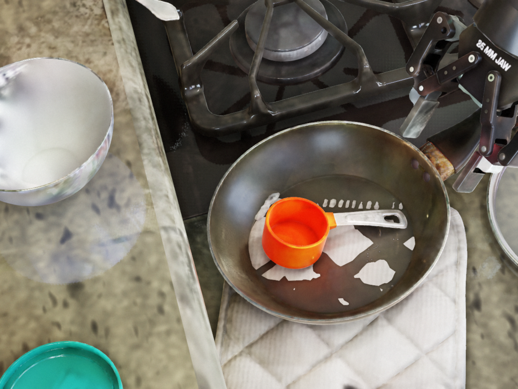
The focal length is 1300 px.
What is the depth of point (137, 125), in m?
0.997
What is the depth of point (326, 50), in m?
1.227
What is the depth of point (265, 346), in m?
1.049
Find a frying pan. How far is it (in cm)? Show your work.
Position in the image: (372, 152)
Edges: (207, 233), (449, 211)
Span in the image = sqrt((449 - 207)**2 + (233 - 211)**2) = 243 px
Real span ~ 20.2 cm
Depth = focal length * real span / span in the image = 1300 * 20.2 / 243 = 108.1 cm
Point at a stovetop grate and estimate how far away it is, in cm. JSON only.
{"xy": [206, 120], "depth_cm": 116.9}
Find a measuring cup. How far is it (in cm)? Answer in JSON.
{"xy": [300, 223], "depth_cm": 110.7}
